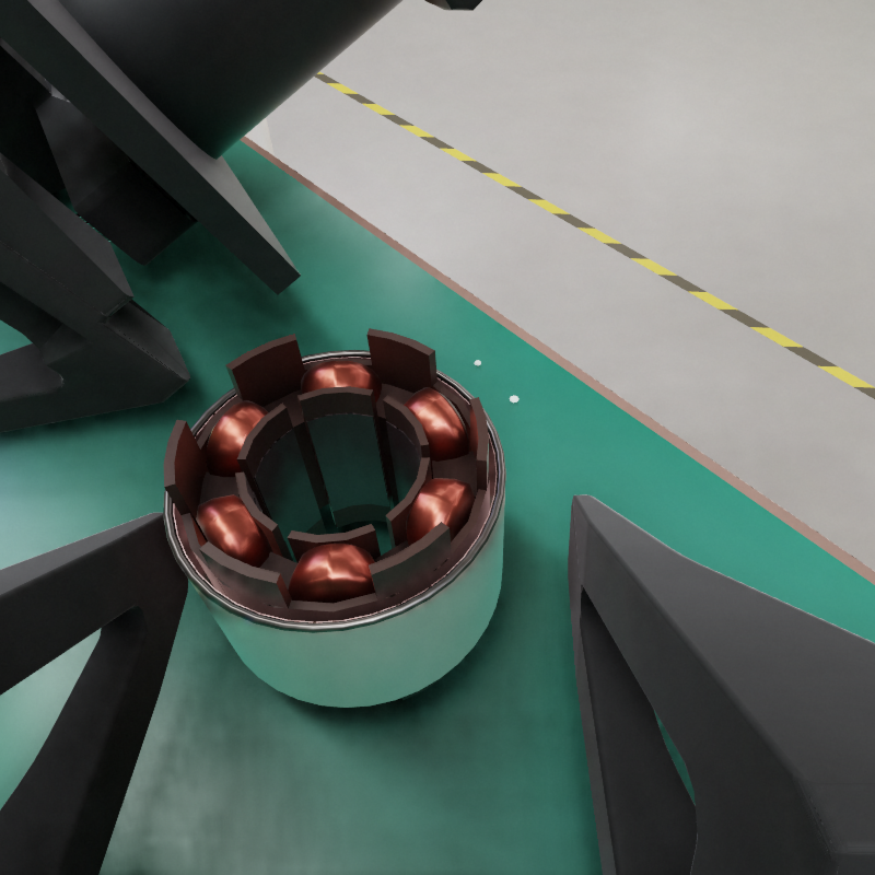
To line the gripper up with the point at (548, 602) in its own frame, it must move 2 centimetres down.
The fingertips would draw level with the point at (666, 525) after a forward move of 2 centimetres.
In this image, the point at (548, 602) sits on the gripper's right.
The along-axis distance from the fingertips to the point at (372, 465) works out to 1 centimetre.
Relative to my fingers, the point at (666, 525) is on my right.
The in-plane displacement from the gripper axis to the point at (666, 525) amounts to 5 centimetres right and 1 centimetre down.
